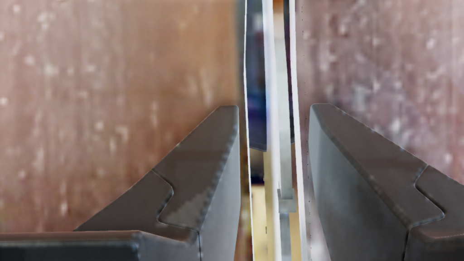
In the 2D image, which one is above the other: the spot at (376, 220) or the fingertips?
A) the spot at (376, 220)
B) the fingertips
B)
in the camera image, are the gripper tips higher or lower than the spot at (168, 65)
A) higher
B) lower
B)
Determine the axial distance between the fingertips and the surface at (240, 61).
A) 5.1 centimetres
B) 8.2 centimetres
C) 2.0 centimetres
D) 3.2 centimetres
C)
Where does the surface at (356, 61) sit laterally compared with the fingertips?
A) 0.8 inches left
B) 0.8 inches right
B)
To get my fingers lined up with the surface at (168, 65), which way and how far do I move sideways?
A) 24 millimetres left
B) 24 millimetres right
A)
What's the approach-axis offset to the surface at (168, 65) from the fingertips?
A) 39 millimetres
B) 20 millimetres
B)
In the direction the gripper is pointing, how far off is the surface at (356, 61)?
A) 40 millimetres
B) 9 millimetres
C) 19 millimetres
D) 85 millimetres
C)
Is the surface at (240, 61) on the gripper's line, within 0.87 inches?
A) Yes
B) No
A)
